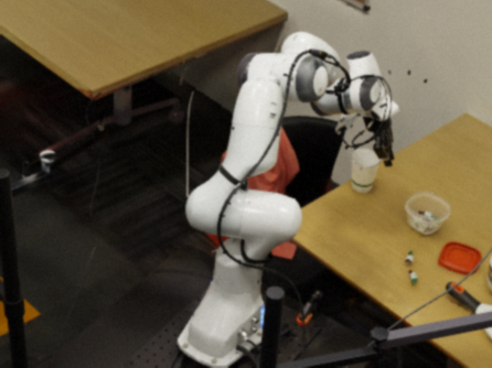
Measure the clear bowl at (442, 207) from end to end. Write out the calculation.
True size ≈ 12.0 cm
Endpoints: (411, 196), (441, 226)
Size in the image = √((441 - 411)² + (226 - 196)²) = 42 px
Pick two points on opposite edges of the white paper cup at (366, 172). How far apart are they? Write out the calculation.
True size ≈ 12.6 cm
Endpoints: (366, 149), (366, 191)
Size in the image = 191 - 149 = 42 px
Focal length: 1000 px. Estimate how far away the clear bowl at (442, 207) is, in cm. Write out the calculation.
Distance = focal length · true size / size in the image = 1000 · 12.0 / 42 = 285.7 cm
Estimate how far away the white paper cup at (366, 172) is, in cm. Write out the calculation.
Distance = focal length · true size / size in the image = 1000 · 12.6 / 42 = 300.0 cm
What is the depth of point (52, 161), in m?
2.33
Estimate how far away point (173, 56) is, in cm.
347.3
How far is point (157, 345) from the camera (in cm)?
235.5
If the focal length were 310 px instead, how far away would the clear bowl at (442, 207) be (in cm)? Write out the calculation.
Distance = focal length · true size / size in the image = 310 · 12.0 / 42 = 88.6 cm
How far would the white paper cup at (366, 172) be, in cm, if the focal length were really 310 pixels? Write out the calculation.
Distance = focal length · true size / size in the image = 310 · 12.6 / 42 = 93.0 cm
